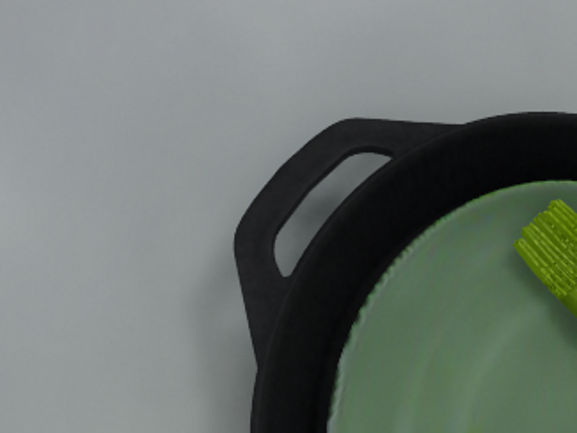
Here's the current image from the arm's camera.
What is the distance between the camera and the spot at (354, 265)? 7.0 in.
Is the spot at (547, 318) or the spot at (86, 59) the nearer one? The spot at (547, 318).
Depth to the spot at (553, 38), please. 9.3 in.
